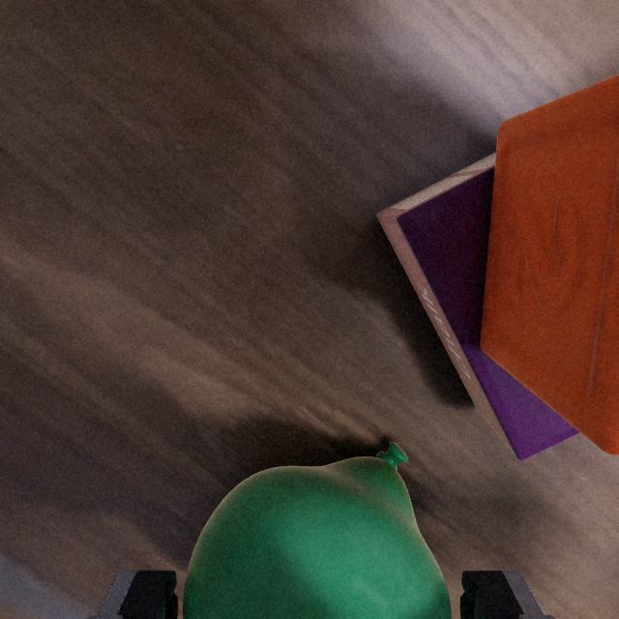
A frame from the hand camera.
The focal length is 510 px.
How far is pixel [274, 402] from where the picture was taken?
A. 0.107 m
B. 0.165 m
B.
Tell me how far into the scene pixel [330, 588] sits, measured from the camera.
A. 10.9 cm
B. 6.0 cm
A.
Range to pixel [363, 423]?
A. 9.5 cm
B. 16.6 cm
B.
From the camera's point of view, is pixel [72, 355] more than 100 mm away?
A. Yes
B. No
A.
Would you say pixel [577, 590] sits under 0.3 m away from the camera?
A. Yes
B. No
A.
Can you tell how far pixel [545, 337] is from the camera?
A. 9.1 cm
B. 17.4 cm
A.
